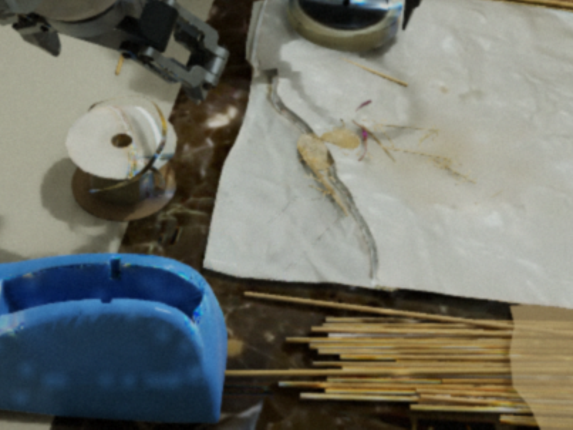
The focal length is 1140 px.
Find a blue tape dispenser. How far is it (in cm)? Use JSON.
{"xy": [172, 341], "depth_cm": 63.6}
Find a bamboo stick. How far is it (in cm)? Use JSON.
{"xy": [459, 372], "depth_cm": 69.2}
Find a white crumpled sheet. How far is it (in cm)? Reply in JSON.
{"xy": [489, 108], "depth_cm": 87.5}
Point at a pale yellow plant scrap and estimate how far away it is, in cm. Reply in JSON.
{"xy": [333, 137], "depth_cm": 84.6}
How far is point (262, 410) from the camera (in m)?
0.69
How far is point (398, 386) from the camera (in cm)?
69.0
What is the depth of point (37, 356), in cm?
65.4
